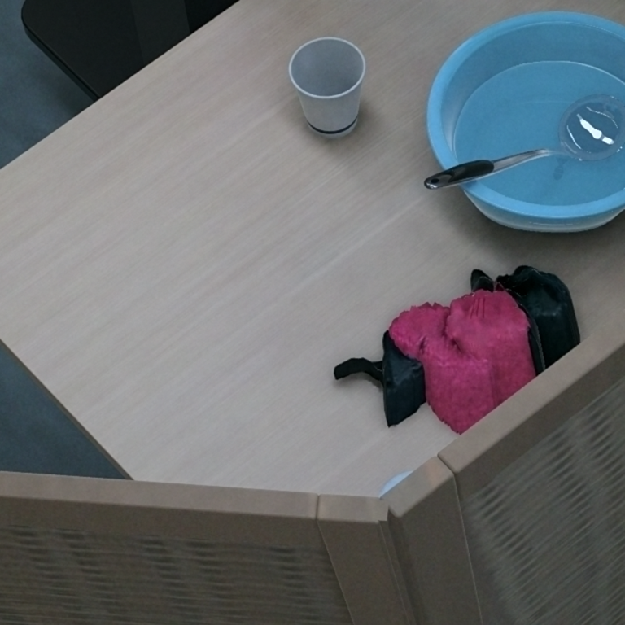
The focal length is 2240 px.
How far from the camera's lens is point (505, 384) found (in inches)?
85.65

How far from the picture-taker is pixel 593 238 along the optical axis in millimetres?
2285

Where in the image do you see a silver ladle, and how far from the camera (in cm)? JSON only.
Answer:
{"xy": [473, 169], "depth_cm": 220.1}

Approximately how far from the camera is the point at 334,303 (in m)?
2.27

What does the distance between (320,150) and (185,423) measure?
352 mm

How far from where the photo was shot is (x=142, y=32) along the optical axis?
280.4cm

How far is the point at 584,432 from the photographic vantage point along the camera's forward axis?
1.11m

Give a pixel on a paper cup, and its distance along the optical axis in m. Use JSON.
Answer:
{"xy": [322, 79], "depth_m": 2.378}

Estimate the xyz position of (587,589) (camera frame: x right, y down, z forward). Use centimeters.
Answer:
(15.8, 16.0, 129.1)

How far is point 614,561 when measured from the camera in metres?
1.29

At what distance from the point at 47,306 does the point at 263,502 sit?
1305 millimetres

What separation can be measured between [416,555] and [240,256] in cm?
127.4

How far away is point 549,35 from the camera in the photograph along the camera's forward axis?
2324mm

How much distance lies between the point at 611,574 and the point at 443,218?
1.04 meters

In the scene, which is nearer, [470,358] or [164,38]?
[470,358]

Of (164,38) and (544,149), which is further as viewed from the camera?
(164,38)

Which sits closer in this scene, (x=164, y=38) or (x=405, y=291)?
(x=405, y=291)

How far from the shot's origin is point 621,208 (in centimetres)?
224.8

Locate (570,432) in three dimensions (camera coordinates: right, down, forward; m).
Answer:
(0.127, 0.059, 1.102)
